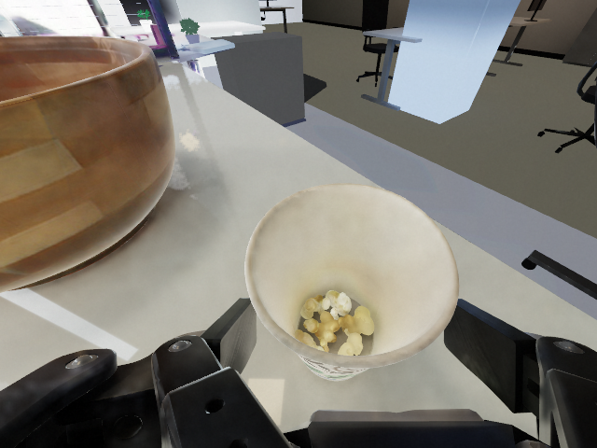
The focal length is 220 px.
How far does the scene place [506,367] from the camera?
6.1cm

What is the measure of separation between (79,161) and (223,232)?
0.412 feet

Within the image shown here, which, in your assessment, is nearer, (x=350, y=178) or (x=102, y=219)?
(x=102, y=219)

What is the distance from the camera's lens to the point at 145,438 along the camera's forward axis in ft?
0.178

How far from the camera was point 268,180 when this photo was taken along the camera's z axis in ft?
1.039

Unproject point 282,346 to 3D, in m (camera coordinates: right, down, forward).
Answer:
(-0.010, 0.092, 0.169)

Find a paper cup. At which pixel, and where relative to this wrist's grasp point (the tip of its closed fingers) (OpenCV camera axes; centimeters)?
(322, 233), offset (-1.0, -3.7, 2.6)

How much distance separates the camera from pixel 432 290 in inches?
3.43

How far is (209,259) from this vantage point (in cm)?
23.1

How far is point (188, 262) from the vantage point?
0.229 meters

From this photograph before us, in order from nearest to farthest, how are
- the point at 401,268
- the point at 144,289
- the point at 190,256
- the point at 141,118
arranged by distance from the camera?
the point at 401,268
the point at 141,118
the point at 144,289
the point at 190,256

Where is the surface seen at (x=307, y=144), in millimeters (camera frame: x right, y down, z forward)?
(21, -137, 385)

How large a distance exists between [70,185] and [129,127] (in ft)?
0.172

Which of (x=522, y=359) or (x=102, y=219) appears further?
(x=102, y=219)

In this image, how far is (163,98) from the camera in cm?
21.3

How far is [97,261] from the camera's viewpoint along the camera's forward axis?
0.239 meters

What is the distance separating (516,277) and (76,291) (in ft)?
1.307

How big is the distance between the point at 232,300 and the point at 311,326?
7.7cm
